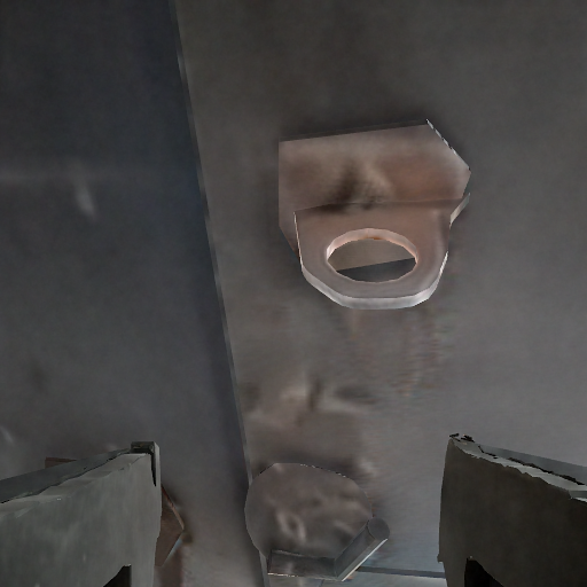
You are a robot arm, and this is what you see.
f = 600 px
Camera distance of point (239, 73)? about 0.067 m
Is it the case that point (234, 88) is closer to the camera than point (447, 310)? yep
depth from camera for point (345, 89) about 0.069 m
Compare the depth of point (537, 351) and point (380, 166). Which is farther? point (537, 351)
Estimate depth: point (507, 210). about 0.079 m
Between point (447, 310) and point (507, 210), how far is it? about 0.018 m
